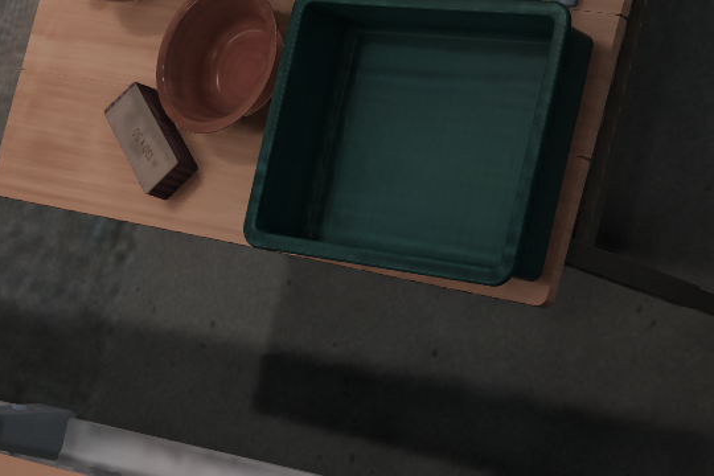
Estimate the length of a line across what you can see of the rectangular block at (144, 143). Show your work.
True size ≈ 6.3 cm
Opposite edges: (124, 154), (176, 126)
Size in pixels = √((176 − 124)² + (154 − 126)²) = 59 px
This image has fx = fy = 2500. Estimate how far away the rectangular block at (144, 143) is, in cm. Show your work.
Depth = focal length × true size / size in pixels = 2500 × 6.3 / 59 = 266.9 cm
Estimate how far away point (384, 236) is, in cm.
246.4
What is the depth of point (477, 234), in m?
2.390
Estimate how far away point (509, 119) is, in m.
2.395
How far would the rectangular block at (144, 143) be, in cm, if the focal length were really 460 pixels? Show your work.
Depth = focal length × true size / size in pixels = 460 × 6.3 / 59 = 49.1 cm
